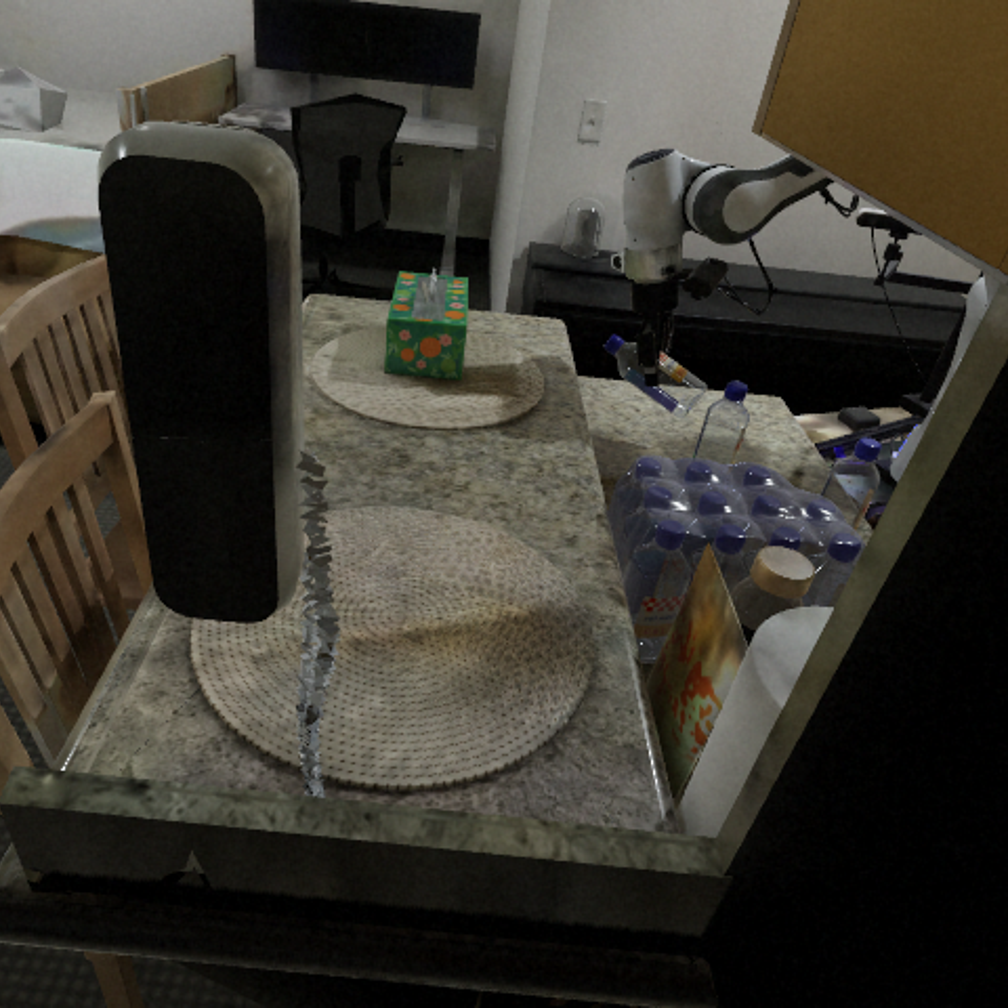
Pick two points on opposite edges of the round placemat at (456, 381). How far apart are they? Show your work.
Actual size: about 37.1 cm
Edge pixels: (311, 371), (545, 388)
Size in pixels = sqrt((545 - 311)^2 + (388 - 371)^2) = 235 px
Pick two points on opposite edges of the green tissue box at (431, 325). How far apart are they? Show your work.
Actual size: about 12.1 cm
Edge pixels: (386, 321), (465, 329)
Size in pixels = sqrt((465 - 386)^2 + (329 - 321)^2) = 79 px
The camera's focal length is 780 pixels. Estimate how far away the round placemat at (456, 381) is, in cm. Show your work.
Depth = focal length * actual size / size in pixels = 780 * 37.1 / 235 = 123.1 cm
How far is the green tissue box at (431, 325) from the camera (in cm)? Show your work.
Depth = focal length * actual size / size in pixels = 780 * 12.1 / 79 = 119.5 cm
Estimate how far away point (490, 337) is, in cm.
141.0
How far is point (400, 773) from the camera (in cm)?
63.1
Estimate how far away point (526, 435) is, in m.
1.122
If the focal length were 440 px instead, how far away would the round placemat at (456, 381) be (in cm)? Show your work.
Depth = focal length * actual size / size in pixels = 440 * 37.1 / 235 = 69.5 cm
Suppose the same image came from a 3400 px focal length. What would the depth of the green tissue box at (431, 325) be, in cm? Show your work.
Depth = focal length * actual size / size in pixels = 3400 * 12.1 / 79 = 520.8 cm
